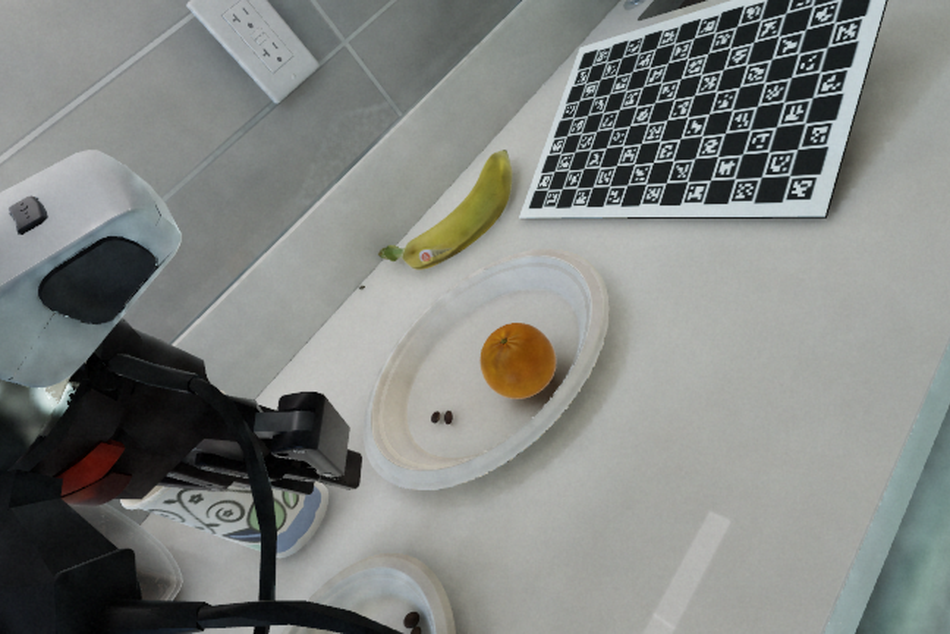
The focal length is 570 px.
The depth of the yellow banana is 598mm.
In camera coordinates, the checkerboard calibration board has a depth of 432mm.
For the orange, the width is 50mm.
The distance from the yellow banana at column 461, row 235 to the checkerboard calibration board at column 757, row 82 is 310mm.
